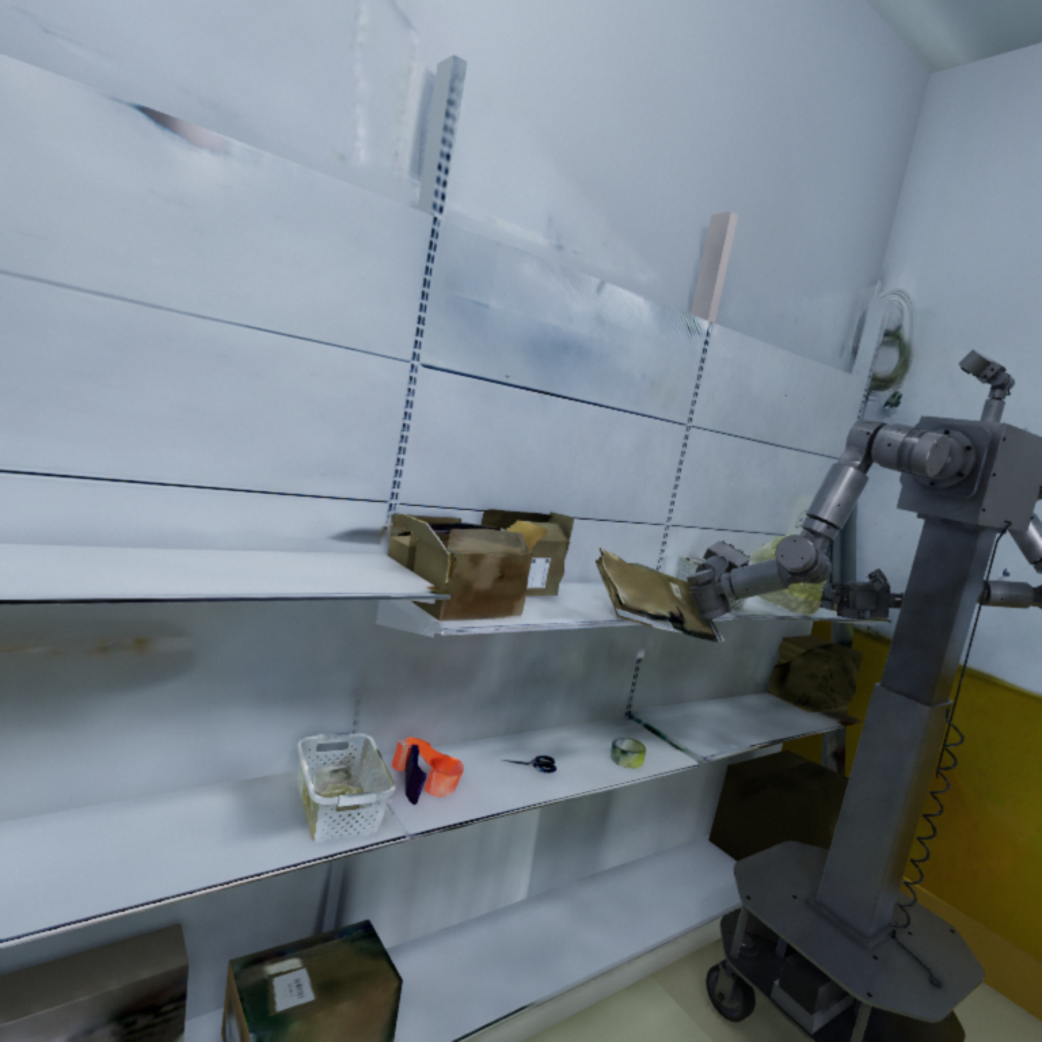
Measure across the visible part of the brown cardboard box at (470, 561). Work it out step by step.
Real size ≈ 20.4 cm
Endpoints: (468, 620), (472, 523)
Size in the image = sqrt((472 - 468)^2 + (620 - 523)^2) = 97 px
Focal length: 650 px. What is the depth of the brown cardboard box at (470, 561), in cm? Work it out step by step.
Distance = focal length * real size / size in the image = 650 * 20.4 / 97 = 136.7 cm
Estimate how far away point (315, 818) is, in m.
1.213
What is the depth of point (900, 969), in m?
1.577
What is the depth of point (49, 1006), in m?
1.139
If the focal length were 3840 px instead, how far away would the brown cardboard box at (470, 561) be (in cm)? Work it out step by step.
Distance = focal length * real size / size in the image = 3840 * 20.4 / 97 = 807.6 cm
